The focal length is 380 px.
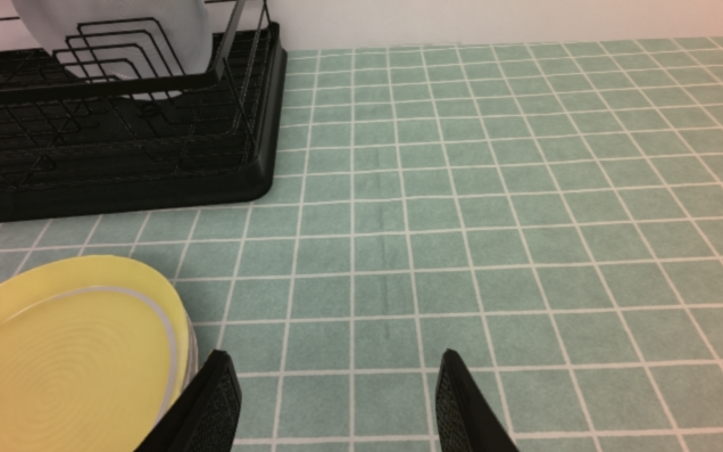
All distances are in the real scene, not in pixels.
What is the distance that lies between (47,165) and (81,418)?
28.7 cm

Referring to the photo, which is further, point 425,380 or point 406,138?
point 406,138

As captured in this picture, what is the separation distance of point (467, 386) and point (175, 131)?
1.383 ft

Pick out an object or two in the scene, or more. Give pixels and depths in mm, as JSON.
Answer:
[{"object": "black dish rack", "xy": [155, 82], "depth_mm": 268}, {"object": "pale lavender plate", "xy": [169, 385], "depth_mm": 241}]

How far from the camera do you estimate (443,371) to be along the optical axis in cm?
10.4

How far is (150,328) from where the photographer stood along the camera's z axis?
0.878ft

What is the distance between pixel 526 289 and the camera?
29.0 centimetres

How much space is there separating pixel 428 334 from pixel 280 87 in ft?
1.165

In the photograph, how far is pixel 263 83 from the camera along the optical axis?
1.555ft

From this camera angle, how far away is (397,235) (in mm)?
330

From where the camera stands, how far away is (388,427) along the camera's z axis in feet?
0.773

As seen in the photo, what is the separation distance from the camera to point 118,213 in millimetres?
364

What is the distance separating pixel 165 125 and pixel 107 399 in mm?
297

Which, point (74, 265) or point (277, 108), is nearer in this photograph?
point (74, 265)

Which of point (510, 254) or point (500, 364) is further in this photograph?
point (510, 254)

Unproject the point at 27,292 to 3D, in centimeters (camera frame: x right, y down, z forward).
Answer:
(-24.6, 4.9, 28.1)

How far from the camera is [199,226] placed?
349 millimetres

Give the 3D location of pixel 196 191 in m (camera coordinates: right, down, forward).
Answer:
(-0.155, -0.032, 0.356)
